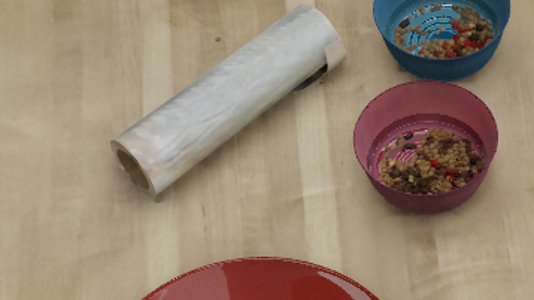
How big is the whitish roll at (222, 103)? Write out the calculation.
True span: about 21.6 cm
Edges: (125, 173), (332, 25)
Span in the image = sqrt((332 - 125)^2 + (173 - 25)^2) = 254 px
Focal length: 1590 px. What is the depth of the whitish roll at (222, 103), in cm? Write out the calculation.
Depth = focal length * true span / span in the image = 1590 * 21.6 / 254 = 135.2 cm
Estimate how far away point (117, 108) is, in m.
1.388
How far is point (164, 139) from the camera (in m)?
1.304
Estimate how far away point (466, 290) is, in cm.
128.3
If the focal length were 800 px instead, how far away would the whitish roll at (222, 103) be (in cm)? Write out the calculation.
Depth = focal length * true span / span in the image = 800 * 21.6 / 254 = 68.0 cm
